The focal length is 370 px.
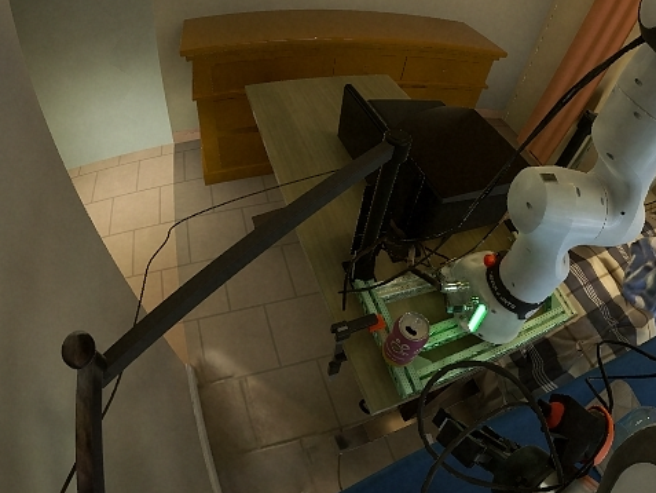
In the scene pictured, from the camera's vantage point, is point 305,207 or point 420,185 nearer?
point 305,207

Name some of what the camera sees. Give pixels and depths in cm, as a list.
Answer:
- purple soda can [411, 342]: 55.8 cm

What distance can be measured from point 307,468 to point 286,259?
977 mm

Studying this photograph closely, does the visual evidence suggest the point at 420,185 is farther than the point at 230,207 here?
No

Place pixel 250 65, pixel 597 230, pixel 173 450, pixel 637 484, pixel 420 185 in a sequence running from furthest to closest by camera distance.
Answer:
pixel 250 65 → pixel 173 450 → pixel 420 185 → pixel 597 230 → pixel 637 484

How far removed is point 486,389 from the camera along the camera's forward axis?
1270 millimetres

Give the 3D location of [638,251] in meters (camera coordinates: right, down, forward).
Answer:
(1.178, -0.007, 1.053)

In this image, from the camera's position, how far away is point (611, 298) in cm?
91.6

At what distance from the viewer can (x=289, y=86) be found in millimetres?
1321

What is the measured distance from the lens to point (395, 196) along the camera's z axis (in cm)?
66.2

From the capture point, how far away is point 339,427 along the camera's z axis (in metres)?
1.33

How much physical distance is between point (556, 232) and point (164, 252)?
177.0cm

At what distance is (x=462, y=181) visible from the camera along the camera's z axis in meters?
0.75

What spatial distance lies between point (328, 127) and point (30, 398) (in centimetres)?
107.0

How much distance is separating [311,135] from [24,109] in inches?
32.99

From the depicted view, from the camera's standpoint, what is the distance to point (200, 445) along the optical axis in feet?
3.74

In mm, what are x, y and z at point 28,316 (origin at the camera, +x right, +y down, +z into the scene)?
(-395, 79, 367)

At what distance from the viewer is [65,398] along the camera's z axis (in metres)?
0.40
